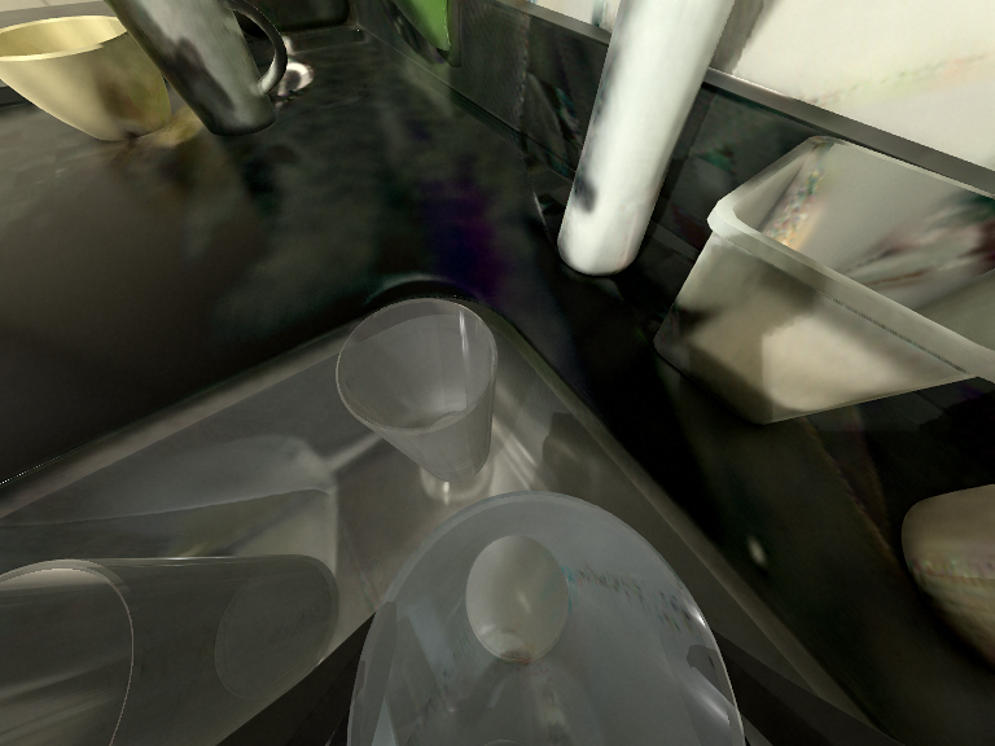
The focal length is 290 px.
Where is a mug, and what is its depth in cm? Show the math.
Position in the image: (220, 75)
Edge pixels: (166, 80), (255, 7)
Span in the image = √((255 - 166)² + (80 - 7)²) = 115 px
True span ≈ 9.2 cm
Depth = focal length · true span / span in the image = 290 · 9.2 / 115 = 23.2 cm
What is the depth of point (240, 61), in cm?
24.0
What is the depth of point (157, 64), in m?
0.23
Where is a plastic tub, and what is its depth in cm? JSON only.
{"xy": [845, 249], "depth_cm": 13.1}
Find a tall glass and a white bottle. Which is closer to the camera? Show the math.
Tall glass: at (438, 354), depth ≈ 19.4 cm
White bottle: at (654, 73), depth ≈ 10.9 cm
Compare the depths: 10.9 < 19.4
Closer to the camera: white bottle
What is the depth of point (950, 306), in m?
0.11
